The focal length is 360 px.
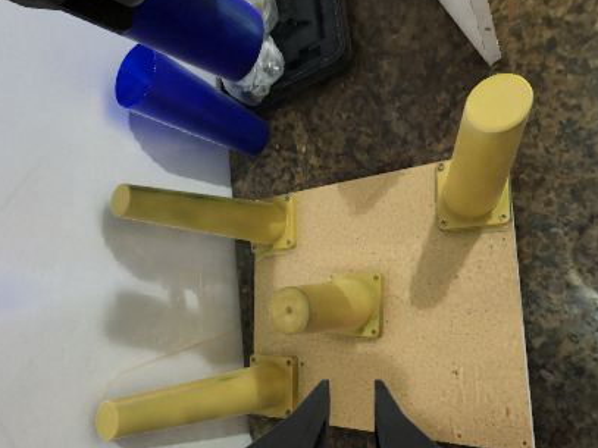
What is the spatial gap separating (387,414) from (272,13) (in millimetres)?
476

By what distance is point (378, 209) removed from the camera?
35.8 centimetres

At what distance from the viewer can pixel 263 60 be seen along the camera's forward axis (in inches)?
17.78

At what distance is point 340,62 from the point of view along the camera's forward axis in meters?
0.420

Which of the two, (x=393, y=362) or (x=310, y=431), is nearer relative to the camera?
(x=310, y=431)

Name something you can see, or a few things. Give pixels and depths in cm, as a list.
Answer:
- blue cup [171,102]: 38.6 cm
- yellow leg [354,303]: 27.9 cm
- square tan board [441,234]: 31.2 cm

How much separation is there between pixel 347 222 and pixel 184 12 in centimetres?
22.1

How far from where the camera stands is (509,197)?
0.898 ft

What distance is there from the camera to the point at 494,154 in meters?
0.179

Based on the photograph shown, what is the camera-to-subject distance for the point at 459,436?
0.890 ft

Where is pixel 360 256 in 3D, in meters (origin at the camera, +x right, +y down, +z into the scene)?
(0.066, 0.034, 0.361)

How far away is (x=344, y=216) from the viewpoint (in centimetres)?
38.2

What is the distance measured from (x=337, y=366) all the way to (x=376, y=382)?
241mm

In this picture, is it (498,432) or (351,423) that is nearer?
(498,432)

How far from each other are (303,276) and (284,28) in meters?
0.321

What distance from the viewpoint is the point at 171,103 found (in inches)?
15.24

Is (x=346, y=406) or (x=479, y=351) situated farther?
(x=346, y=406)

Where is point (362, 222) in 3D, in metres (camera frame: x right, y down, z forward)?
(0.068, 0.000, 0.367)
